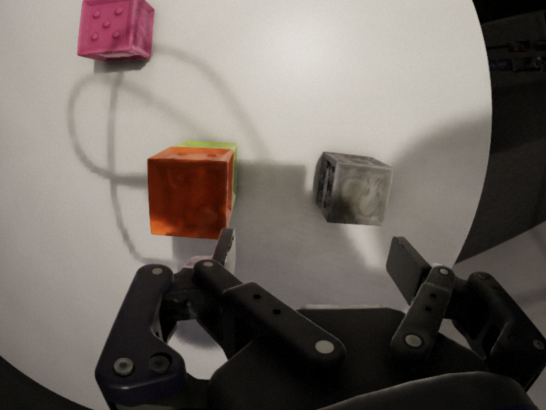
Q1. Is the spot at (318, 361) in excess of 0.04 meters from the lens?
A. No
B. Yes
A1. B

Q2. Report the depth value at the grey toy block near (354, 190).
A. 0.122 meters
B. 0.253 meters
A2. B

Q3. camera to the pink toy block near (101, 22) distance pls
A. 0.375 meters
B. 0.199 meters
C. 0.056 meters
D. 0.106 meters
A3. B

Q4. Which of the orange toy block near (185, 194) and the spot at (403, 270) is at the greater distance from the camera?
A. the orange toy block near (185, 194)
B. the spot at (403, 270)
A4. A

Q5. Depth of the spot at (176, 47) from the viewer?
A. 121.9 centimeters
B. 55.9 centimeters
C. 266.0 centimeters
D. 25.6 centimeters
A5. D

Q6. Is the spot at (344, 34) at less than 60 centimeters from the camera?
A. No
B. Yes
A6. B

